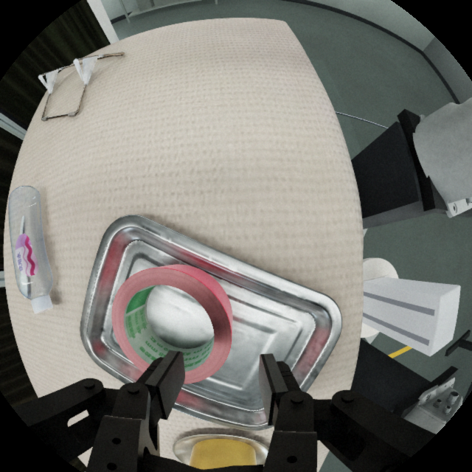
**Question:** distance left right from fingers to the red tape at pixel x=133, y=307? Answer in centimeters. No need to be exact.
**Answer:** 8 left

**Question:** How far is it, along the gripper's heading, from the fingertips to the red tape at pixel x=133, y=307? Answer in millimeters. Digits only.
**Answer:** 55

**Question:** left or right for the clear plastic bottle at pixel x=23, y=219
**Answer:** left

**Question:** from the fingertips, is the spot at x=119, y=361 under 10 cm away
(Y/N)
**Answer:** N.

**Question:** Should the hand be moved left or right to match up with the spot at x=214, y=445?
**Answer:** left

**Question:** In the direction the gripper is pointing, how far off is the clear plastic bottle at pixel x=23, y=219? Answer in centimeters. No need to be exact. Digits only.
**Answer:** 4

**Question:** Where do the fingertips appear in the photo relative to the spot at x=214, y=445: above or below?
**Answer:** Above.

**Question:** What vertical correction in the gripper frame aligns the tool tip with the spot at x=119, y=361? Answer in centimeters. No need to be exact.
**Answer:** 6 down

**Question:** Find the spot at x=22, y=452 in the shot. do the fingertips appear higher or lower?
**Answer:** Higher.

